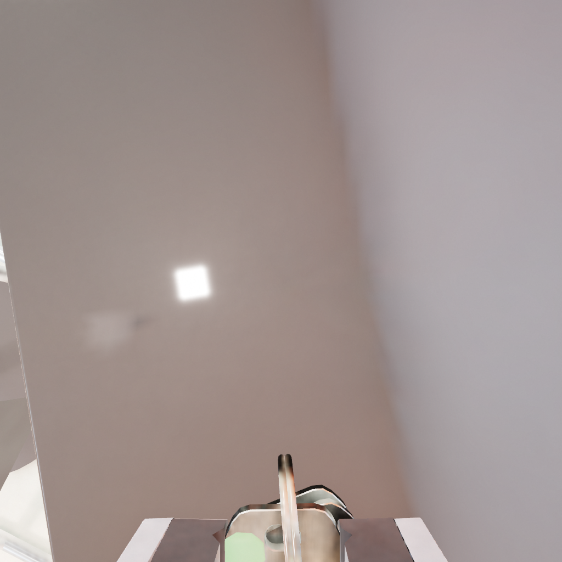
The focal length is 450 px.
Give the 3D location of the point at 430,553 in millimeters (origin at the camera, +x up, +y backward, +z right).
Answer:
(-41, -66, 22)

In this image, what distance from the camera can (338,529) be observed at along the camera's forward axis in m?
0.08

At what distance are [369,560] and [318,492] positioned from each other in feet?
0.06

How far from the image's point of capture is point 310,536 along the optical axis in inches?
2.99

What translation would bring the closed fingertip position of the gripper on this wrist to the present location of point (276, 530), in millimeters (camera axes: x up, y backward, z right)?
(6, 4, -1)

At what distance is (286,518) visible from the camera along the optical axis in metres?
0.07

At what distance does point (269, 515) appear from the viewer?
0.08 metres

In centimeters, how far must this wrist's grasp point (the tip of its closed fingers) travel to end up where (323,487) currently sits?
1.4

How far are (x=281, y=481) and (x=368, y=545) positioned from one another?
1.7cm

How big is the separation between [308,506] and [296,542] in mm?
13

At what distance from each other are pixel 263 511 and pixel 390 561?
0.02m

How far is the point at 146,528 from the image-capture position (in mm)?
74

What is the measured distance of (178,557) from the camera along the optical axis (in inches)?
2.60

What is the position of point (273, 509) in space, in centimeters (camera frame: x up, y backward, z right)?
(-3.9, -7.6, -0.1)

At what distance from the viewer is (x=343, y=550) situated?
7.4 cm

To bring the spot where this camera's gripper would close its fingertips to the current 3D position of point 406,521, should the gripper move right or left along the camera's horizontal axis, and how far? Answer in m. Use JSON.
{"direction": "right", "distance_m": 0.021}

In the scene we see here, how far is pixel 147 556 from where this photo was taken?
0.07 metres

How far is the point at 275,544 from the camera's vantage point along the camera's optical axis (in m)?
0.08

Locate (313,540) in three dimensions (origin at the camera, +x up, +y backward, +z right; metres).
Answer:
(-0.044, -0.076, 0.006)
